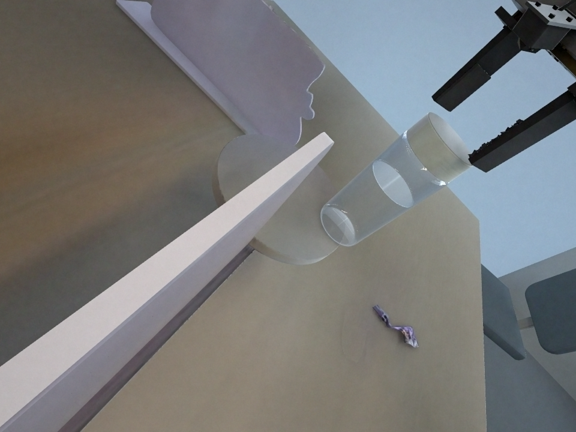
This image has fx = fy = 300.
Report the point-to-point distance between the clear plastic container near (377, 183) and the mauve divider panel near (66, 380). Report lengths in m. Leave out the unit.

0.292

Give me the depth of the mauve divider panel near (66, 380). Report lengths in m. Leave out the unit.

0.067

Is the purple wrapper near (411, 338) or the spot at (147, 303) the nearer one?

spot at (147, 303)

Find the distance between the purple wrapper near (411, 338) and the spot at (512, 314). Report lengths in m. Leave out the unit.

1.396

